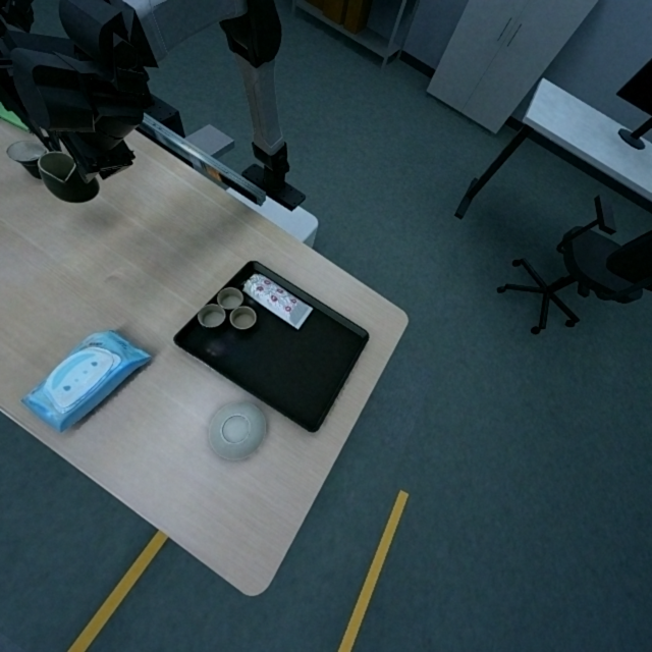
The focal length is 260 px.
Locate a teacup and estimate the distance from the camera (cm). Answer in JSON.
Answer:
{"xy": [246, 321], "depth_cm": 62.0}

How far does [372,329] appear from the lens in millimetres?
702

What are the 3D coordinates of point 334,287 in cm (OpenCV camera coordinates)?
(2.4, -10.7, 72.7)

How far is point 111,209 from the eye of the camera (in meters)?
0.670

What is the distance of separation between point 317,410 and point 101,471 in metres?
0.408

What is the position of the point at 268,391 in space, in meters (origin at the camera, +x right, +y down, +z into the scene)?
(-0.128, 0.146, 0.576)

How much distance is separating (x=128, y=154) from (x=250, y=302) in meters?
0.347

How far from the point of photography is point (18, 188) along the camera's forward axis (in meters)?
0.636

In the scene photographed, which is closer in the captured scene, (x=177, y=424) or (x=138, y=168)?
(x=177, y=424)

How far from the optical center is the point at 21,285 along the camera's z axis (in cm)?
55.4

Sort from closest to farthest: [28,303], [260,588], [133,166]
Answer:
[260,588] < [28,303] < [133,166]

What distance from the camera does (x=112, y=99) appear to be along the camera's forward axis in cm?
34.7

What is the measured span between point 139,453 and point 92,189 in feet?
1.821

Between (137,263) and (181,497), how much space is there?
1.736ft

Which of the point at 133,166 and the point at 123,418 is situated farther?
the point at 133,166

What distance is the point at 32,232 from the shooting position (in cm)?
60.2

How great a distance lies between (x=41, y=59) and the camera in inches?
11.47

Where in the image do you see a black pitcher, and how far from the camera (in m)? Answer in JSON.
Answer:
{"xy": [59, 166], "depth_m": 0.552}

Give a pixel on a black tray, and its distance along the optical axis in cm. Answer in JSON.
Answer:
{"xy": [277, 348], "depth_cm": 61.8}

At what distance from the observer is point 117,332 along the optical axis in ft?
1.837
